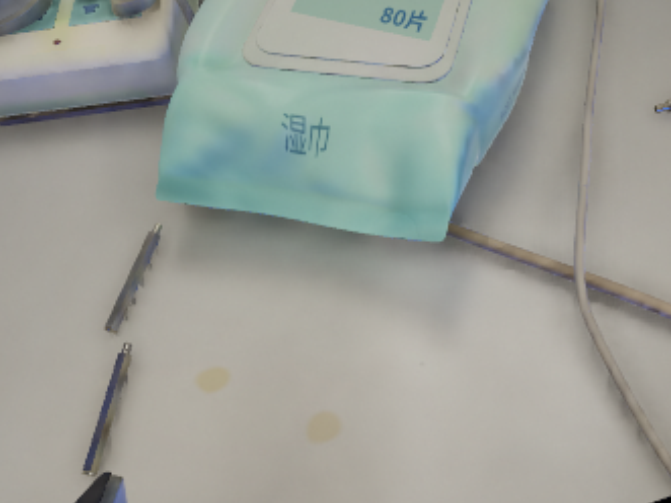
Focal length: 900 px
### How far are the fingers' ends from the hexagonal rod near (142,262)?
246mm

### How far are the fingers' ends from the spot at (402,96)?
211mm

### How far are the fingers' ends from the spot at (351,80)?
229mm

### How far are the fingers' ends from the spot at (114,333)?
235mm

